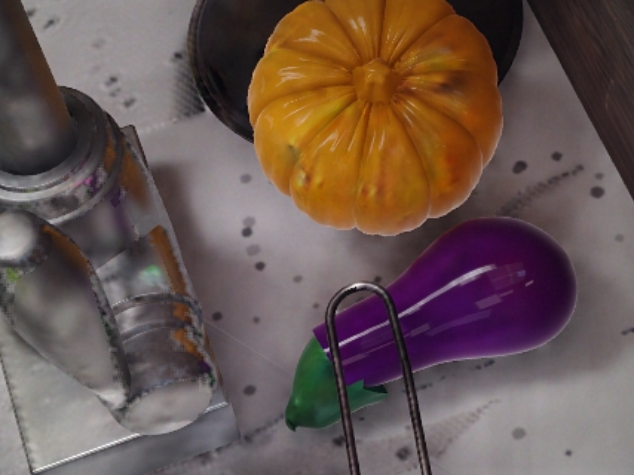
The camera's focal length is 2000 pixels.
Query: depth from camera for the orange pumpkin seen at column 322, row 107
(in mm) Number only.
Result: 481
Query: Estimate the real-world distance between the orange pumpkin seen at column 322, row 107 and the faucet handle seen at column 76, row 330. (in mm) Number only.
Result: 100
Query: depth from camera for the purple eggplant seen at column 521, row 279
(in mm) Number only.
Result: 466
Query: distance from camera to the faucet handle seen at column 76, row 330? (in mm) Number only.
Result: 412
Query: the camera and point column 412, row 101 less than 200 mm apart?
Result: no
Query: what depth is point column 302, row 94 at
(in mm) Number only.
Result: 484
